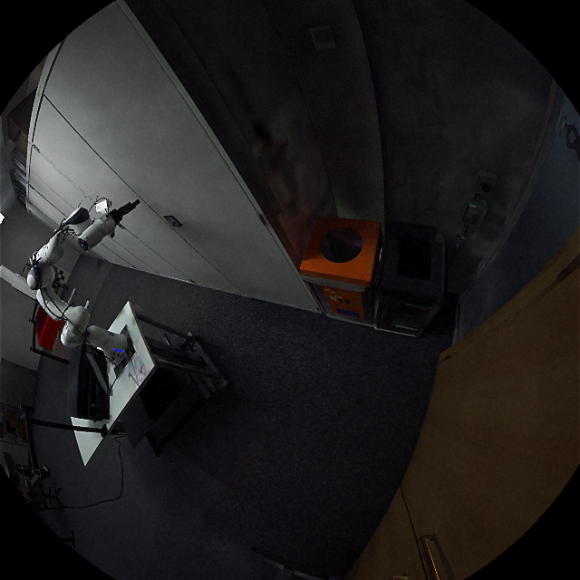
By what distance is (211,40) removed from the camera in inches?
13.64

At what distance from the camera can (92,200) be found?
108.5 cm

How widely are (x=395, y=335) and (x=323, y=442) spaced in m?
0.843

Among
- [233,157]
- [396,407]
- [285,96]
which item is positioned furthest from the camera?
[396,407]

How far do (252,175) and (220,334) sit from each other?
1.462 meters

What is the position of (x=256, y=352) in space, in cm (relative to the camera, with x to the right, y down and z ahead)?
(-25.4, 46.4, 168.7)

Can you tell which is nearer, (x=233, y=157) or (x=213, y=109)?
(x=213, y=109)

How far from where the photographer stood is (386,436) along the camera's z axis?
3.772ft

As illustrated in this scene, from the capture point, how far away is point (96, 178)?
2.707 feet

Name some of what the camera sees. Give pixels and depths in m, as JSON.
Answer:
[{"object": "cabinet door", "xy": [159, 158], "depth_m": 0.624}, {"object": "black bin", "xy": [398, 283], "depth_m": 0.875}, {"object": "orange bin", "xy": [348, 299], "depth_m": 1.197}]

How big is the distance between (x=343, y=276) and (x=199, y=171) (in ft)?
2.256

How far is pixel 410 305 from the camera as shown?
0.952 metres

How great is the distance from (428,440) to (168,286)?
268.0 centimetres

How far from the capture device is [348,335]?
59.86 inches

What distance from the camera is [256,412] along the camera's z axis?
1477 millimetres

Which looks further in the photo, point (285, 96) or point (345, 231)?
point (345, 231)

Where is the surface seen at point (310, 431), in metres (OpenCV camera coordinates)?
(0.132, 0.918, 1.313)

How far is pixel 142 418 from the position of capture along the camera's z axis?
4.443 feet
